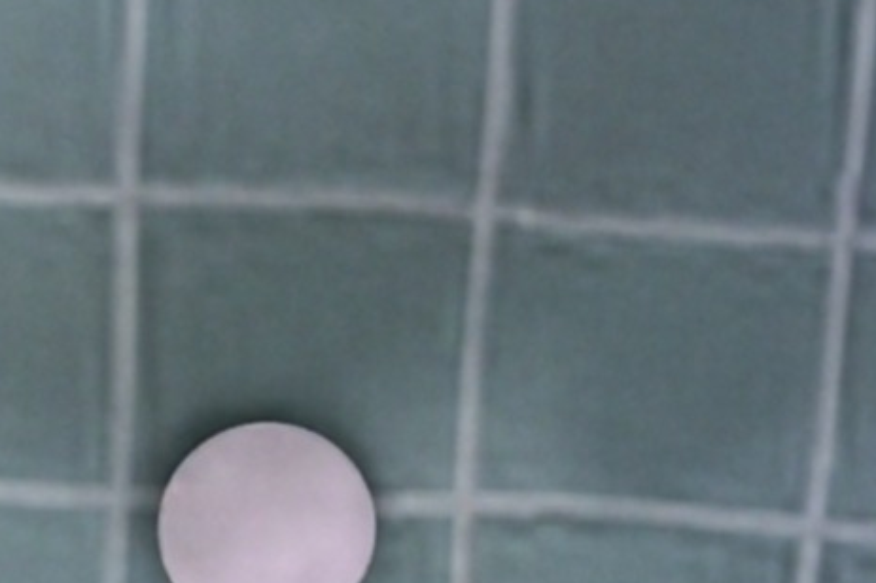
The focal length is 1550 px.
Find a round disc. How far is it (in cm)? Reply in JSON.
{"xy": [292, 498], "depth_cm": 20.2}
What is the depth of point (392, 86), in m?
0.202
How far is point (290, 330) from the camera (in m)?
0.205
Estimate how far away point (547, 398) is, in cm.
20.7
